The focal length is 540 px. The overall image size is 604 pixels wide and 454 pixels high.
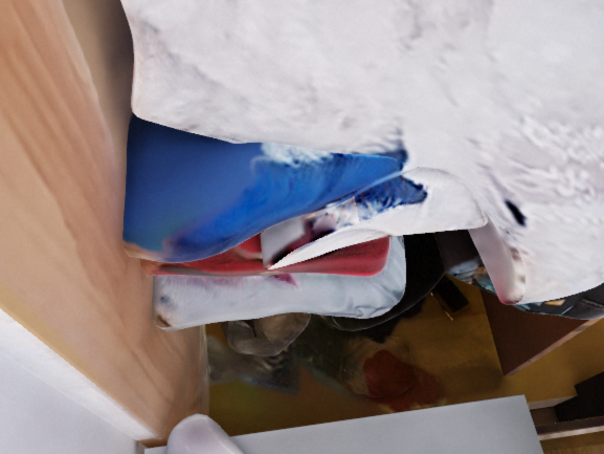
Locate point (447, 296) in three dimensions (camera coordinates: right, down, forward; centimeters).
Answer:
(24.3, 11.5, 90.8)

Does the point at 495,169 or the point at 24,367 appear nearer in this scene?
the point at 24,367

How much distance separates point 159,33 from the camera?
274mm

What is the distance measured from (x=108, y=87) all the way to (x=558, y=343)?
24.59 inches

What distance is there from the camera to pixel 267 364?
2.780ft

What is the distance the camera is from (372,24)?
30.9 centimetres

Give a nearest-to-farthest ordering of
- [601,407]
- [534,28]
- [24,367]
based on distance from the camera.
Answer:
[24,367] → [534,28] → [601,407]

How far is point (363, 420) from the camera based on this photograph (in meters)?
0.495

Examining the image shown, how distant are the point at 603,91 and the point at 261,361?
2.119ft

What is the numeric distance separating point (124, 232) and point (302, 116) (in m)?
0.136

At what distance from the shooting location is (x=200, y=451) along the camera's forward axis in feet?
1.547

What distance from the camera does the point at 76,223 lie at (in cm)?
27.0

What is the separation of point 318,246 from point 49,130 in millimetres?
182

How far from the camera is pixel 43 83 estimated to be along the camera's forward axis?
0.749ft

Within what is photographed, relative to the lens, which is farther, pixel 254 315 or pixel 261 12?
pixel 254 315

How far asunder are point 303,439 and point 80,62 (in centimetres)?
36.0

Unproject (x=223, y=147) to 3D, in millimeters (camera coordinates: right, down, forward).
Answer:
(-50, -51, 348)

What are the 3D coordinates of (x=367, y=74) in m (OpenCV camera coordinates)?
(0.040, -0.091, 0.322)

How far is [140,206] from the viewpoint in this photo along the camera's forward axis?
1.147 feet

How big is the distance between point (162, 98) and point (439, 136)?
17.0cm

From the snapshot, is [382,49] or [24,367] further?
[382,49]

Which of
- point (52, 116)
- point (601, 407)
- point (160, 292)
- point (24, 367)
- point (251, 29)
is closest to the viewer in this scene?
point (52, 116)

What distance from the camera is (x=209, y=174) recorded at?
0.339 meters
